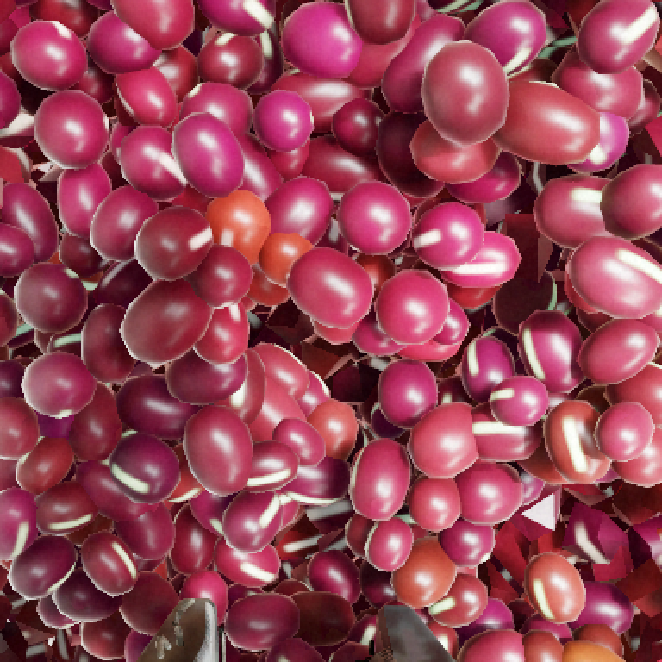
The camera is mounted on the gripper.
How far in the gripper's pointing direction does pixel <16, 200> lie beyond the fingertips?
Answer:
1.7 cm
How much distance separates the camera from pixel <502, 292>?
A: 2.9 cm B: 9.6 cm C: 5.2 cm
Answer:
B
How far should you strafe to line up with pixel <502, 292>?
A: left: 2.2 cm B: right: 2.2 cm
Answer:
B
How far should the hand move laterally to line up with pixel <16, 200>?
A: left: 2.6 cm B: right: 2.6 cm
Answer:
A
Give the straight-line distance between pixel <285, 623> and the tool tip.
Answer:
0.6 cm
